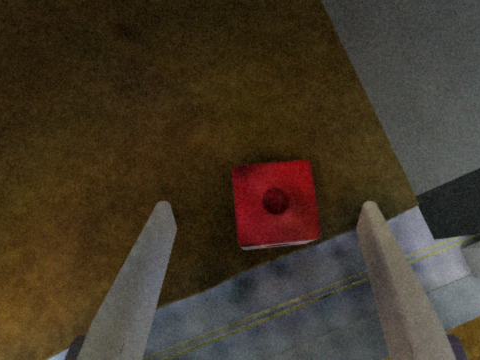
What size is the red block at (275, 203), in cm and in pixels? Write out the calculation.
True size ≈ 3.5 cm
Opposite edges: (272, 162), (279, 246)
Size in the image = √((279 - 272)² + (246 - 162)²) = 84 px
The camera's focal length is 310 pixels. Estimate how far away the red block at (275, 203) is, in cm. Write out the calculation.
Distance = focal length · true size / size in the image = 310 · 3.5 / 84 = 12.9 cm
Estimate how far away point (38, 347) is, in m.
0.142
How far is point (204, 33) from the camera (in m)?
0.189
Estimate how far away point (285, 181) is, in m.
0.131
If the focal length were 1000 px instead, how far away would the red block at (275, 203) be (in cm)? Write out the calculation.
Distance = focal length · true size / size in the image = 1000 · 3.5 / 84 = 41.7 cm
